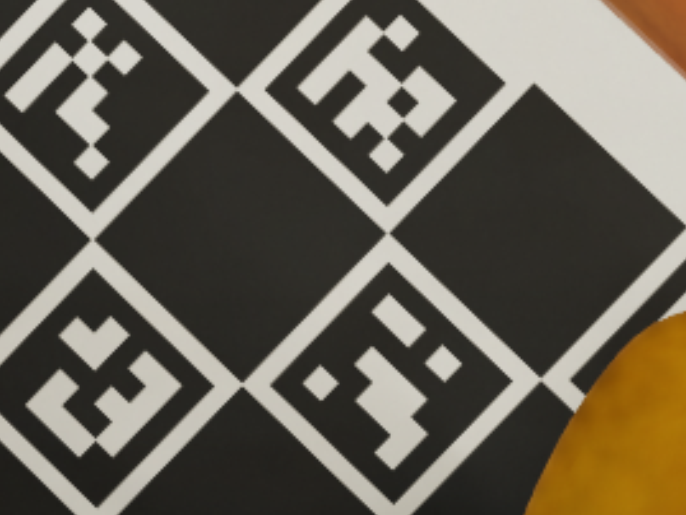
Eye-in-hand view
Input: Tell me the distance between the camera and point 470,113.
[A] 101 mm [B] 202 mm
Output: B
Input: Which is at less depth: point 674,138 or point 610,472?
[A] point 674,138 [B] point 610,472
Output: B
Input: How far does point 498,391 lie from the point of view of this shot?
[A] 108 mm [B] 200 mm [C] 372 mm
Output: B
Input: Quick one: depth of point 31,447?
[A] 115 mm [B] 610 mm [C] 200 mm [D] 350 mm
Output: C
Input: Tell me the distance from the viewpoint to point 133,483.
[A] 665 mm [B] 365 mm [C] 110 mm [D] 200 mm
Output: D
Input: Find the distance between point 289,182 and the camera.
[A] 412 mm [B] 844 mm [C] 1729 mm [D] 201 mm
Output: D
